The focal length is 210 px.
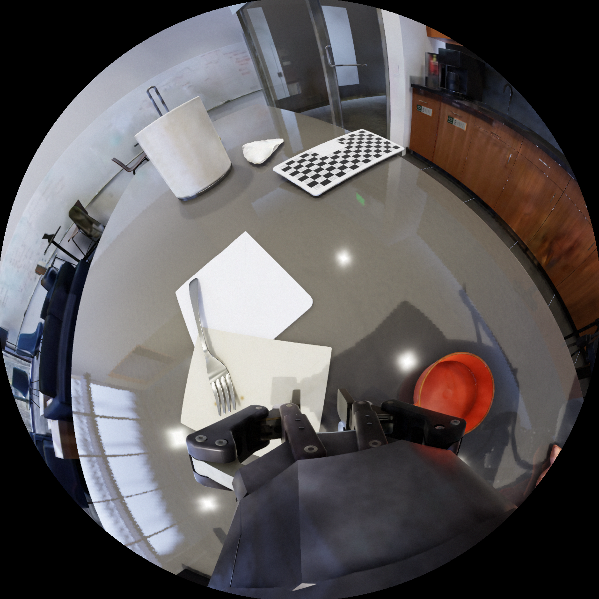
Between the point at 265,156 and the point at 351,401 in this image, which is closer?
the point at 351,401

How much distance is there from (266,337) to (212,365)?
0.234 feet

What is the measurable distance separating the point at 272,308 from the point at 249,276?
6.0cm

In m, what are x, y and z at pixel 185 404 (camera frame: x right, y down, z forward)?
(-0.139, 0.128, 0.204)

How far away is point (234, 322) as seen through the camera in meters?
0.240

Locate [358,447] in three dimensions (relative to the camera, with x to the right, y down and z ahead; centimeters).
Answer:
(2.4, 6.0, 6.7)

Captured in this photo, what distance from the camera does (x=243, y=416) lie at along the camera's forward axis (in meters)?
0.099

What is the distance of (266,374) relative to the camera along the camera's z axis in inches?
8.02

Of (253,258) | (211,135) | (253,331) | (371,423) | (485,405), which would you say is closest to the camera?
(371,423)

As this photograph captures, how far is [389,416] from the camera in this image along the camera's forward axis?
10.7 centimetres

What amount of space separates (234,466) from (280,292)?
0.643 feet

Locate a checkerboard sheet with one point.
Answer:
[323,169]

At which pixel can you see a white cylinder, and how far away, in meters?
[196, 149], 0.319 meters

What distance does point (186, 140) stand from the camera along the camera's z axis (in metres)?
0.289

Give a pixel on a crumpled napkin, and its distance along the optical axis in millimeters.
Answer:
(252, 154), 408 millimeters

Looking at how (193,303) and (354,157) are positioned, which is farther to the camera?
(354,157)

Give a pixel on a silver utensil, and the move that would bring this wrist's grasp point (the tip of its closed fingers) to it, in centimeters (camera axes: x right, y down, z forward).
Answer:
(213, 366), offset (-11.3, -1.0, 5.1)

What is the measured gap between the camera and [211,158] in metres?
0.359

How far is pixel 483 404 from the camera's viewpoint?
0.115m

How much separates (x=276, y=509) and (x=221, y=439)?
6.0 cm

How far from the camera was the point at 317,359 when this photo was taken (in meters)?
0.201
